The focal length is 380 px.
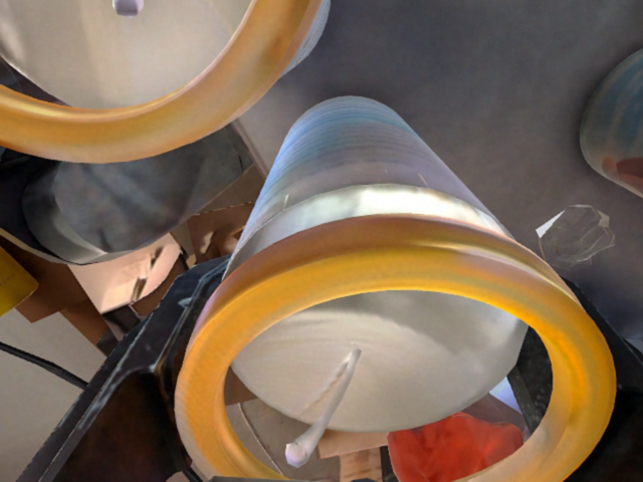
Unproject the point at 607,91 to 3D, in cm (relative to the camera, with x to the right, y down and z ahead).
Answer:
(12.8, -6.7, 16.9)

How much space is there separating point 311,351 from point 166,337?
0.115 ft

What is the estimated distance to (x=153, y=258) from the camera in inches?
22.26

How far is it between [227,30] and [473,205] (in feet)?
0.18

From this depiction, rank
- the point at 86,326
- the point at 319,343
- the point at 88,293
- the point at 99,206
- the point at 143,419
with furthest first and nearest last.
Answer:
the point at 86,326
the point at 88,293
the point at 99,206
the point at 319,343
the point at 143,419

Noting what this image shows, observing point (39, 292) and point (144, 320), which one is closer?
point (144, 320)

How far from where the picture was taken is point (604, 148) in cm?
17.0

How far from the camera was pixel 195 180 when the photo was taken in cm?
32.6

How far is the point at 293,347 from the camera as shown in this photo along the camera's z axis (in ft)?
0.28

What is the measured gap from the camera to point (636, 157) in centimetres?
15.2

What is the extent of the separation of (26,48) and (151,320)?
0.177 ft

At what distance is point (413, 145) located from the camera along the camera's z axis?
9.8 cm

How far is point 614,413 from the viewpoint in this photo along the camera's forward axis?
5.8 cm

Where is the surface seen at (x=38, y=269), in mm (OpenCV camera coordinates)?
(-444, 45, 590)

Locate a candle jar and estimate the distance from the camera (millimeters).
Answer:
[413,364], 88 millimeters

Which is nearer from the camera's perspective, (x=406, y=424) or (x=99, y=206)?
(x=406, y=424)

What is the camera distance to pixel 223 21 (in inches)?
2.61

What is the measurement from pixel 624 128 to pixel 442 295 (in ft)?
0.46
